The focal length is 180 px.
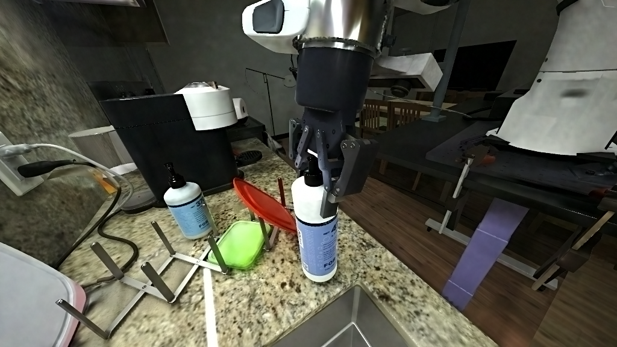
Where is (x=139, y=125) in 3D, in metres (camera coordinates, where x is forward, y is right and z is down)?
(0.435, -0.409, -0.117)

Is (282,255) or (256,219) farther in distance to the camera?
(256,219)

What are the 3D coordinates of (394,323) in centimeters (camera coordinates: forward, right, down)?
(26.4, 12.6, 22.0)

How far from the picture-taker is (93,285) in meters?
0.333

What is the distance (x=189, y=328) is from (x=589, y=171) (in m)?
0.717

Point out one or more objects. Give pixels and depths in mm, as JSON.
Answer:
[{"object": "white bottle", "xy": [306, 197], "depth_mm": 214}, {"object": "metal dish rack", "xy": [167, 295], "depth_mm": 285}, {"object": "red plastic lid", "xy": [251, 198], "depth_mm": 341}]

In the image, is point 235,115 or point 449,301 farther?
point 449,301

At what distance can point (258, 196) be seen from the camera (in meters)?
0.383

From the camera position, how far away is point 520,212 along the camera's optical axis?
48.4cm

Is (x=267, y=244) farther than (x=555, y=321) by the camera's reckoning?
No

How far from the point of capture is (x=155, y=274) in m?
0.266

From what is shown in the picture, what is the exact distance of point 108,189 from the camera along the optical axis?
44.2 cm

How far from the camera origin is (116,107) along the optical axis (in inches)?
15.99

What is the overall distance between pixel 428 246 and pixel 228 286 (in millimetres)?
1510

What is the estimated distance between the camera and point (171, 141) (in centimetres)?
47.9

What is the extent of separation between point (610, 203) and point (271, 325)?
0.475m

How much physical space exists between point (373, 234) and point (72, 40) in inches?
76.39

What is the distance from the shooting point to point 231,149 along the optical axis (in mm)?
587
